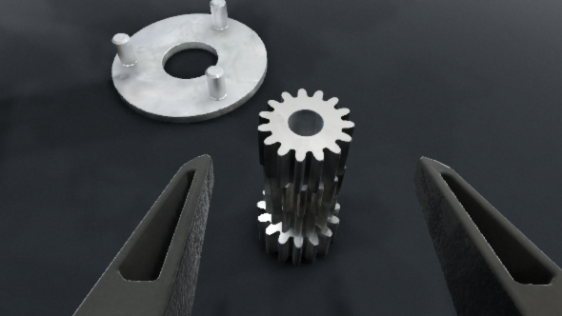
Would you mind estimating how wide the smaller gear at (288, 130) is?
Roughly 0.039m.

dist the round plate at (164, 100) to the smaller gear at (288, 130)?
Roughly 0.184m.

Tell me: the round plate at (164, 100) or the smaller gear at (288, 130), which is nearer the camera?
The smaller gear.

